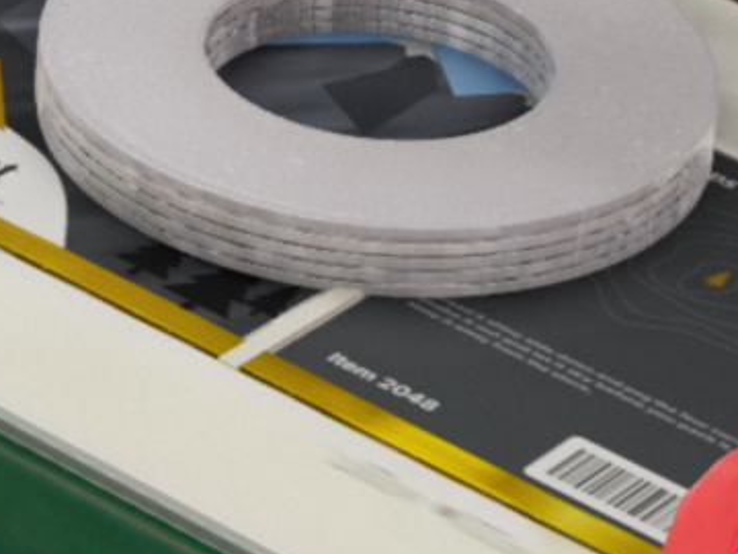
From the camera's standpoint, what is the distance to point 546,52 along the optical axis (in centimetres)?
132.2

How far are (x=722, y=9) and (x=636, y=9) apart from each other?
6.0cm

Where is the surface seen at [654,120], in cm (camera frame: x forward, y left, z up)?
(128.4, -8.2, 4.5)

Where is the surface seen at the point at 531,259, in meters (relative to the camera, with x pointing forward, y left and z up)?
(1.235, -0.045, 0.005)

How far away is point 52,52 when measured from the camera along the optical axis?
128.7cm

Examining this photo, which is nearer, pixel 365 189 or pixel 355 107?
pixel 365 189

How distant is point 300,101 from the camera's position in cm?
131.9

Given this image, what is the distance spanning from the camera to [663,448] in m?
1.177

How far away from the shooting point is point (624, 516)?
3.768 ft

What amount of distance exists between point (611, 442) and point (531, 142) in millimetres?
122

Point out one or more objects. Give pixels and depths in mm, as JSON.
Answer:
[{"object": "white ring", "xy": [599, 103], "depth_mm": 1289}]

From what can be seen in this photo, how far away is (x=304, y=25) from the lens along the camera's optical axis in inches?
53.20

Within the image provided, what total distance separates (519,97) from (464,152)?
0.260 ft

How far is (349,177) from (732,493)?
76.1cm

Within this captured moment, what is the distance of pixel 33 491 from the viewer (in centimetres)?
114.0

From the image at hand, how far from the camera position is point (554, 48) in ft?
4.315
